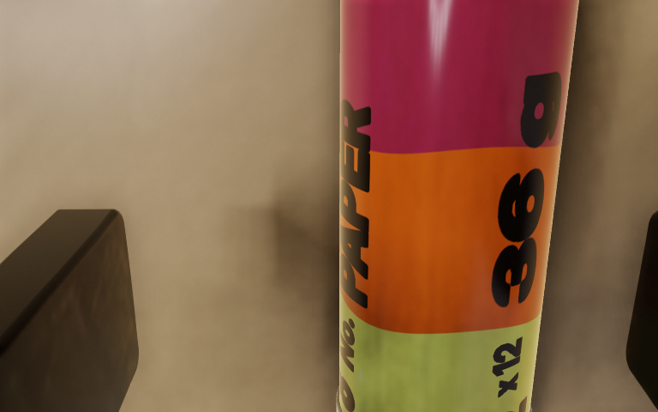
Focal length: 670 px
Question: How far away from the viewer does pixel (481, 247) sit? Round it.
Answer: Pixel (481, 247) sits about 8 centimetres away.

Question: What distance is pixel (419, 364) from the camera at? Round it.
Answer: That's 9 centimetres.

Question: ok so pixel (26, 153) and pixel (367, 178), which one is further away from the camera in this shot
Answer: Pixel (26, 153), I'd say.

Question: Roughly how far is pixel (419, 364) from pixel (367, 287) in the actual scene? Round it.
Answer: Looks like 1 centimetre.

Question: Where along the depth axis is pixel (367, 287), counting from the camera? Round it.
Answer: Estimated at 9 centimetres.

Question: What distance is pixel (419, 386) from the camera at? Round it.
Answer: About 9 centimetres.

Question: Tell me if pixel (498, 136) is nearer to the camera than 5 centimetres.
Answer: No.

